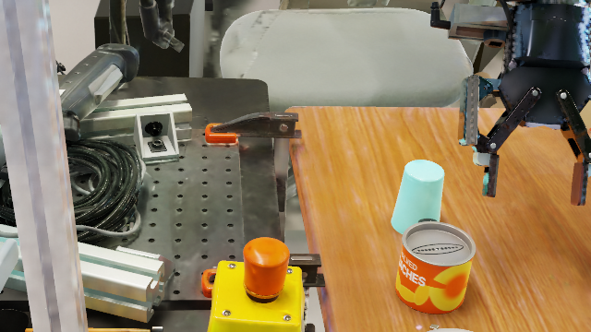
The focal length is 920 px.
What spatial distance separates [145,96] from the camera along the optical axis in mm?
1154

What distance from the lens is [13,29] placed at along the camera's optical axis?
1.591ft

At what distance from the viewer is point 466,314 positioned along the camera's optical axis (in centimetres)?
83.0

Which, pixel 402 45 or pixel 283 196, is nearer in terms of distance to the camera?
pixel 283 196

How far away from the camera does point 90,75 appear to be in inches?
39.21

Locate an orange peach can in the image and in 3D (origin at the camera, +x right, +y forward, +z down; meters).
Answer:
[426,290], at (0.115, 0.814, 0.110)

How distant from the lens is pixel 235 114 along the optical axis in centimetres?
112.7

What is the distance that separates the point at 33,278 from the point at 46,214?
1.95 inches

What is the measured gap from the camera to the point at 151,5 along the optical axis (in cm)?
119.4

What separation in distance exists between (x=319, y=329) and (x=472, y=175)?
963 mm

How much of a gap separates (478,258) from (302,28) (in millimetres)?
1152

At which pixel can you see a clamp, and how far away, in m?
(237, 127), 1.043 m

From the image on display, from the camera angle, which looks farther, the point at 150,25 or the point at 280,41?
the point at 280,41

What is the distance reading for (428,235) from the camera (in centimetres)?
84.4

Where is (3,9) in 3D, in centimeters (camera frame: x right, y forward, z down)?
(-14.8, 46.9, -7.9)

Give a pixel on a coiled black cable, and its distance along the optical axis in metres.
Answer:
(114, 172), 0.908 metres

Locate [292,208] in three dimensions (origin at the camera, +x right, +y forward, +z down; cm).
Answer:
(-0.8, 229.4, 10.7)

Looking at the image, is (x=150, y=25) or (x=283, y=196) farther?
(x=150, y=25)

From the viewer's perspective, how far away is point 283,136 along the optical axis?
1.046 metres

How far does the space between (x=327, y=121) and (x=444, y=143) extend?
0.142m

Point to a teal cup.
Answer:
[421,179]
